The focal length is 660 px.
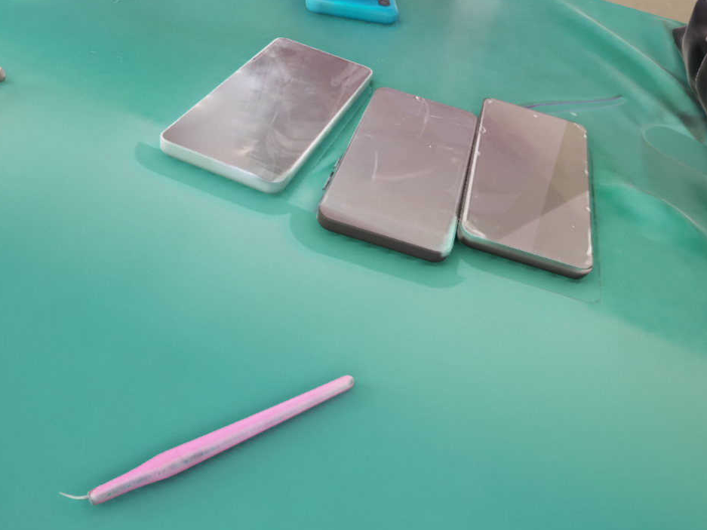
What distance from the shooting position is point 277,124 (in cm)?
40.0

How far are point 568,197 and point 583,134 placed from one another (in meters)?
0.084

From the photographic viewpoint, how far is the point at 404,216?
35.8 cm

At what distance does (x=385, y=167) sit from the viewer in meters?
0.388

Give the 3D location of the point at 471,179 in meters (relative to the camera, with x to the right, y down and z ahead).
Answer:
(0.070, -0.052, 0.396)

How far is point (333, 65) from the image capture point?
1.530 feet

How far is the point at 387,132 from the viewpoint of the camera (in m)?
0.416

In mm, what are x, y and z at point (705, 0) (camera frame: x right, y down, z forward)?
(312, -235, 586)

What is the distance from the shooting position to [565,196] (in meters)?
0.401

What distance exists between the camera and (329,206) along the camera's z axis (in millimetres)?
352

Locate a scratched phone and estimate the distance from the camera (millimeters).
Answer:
(391, 191), 372 millimeters

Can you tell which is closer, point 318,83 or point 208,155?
point 208,155

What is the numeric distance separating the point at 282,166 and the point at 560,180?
175mm

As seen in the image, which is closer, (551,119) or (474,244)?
(474,244)

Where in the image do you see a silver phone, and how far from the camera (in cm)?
[266, 148], 38.0 cm

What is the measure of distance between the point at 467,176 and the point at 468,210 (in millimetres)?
44

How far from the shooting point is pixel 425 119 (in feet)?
1.431

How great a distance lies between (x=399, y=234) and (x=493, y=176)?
0.091m
